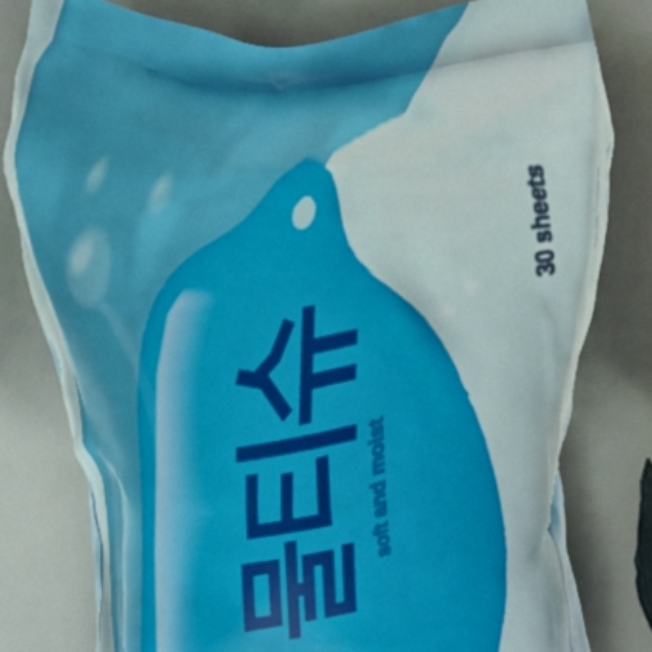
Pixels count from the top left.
Q: How far away does the light blue packet at pixel <278, 381> sit from the point where this was shot?
A: Approximately 10.5 centimetres.
Q: What is the depth value of the spot at pixel <307, 612>?
A: About 10.3 centimetres from the camera.
Q: Determine whether the spot at pixel <469, 74> is located at a distance greater than 9 centimetres from the camera.
A: yes
Q: What's the distance to the spot at pixel <517, 386> from the camera position?
A: It's 10.6 centimetres away.
Q: Is the spot at pixel <88, 247> more in the foreground than the spot at pixel <625, 389>?
A: yes
Q: Please verify whether the lens is less than 22 centimetres from the spot at pixel <609, 381>.
A: yes
Q: How much distance separates the camera from the spot at pixel <248, 62>?
A: That's 13.2 centimetres.
Q: Tell me how far it is between the spot at pixel <609, 381> and the light blue packet at pixel <278, 381>.
A: Close to 8.1 centimetres.
